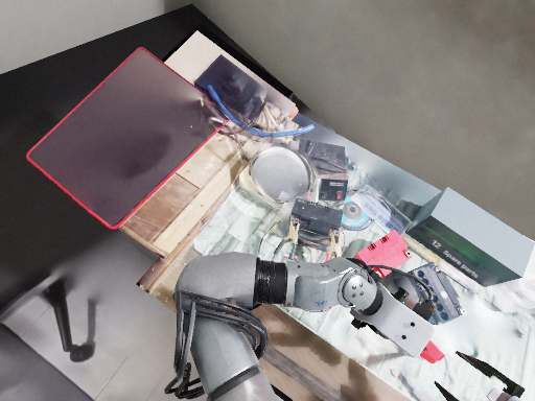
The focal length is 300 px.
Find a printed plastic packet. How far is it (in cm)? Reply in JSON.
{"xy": [376, 207], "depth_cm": 79.5}
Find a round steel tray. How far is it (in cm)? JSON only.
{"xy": [272, 174], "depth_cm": 76.7}
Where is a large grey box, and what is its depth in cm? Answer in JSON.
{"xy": [450, 235], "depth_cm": 68.2}
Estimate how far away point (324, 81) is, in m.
1.707
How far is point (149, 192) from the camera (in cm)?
70.5
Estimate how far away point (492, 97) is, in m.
1.106
